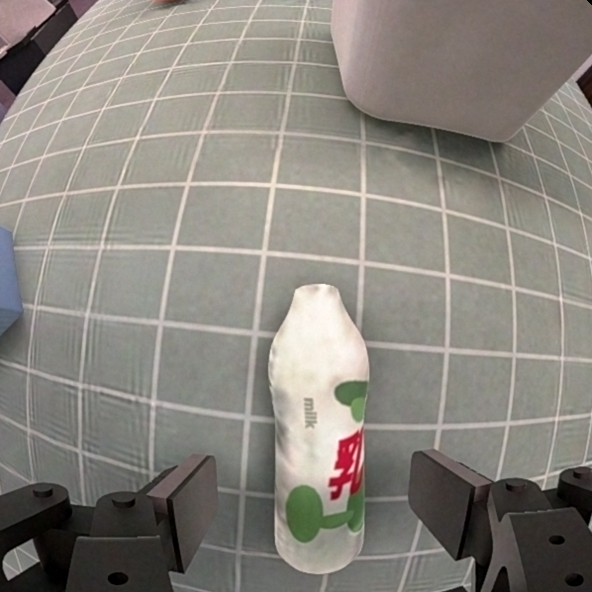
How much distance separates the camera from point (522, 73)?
0.10 metres
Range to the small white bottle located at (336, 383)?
0.09 metres
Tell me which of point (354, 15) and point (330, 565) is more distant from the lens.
point (354, 15)
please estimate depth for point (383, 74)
0.12 metres
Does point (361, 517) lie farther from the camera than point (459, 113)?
nope
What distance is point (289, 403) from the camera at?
0.10 metres
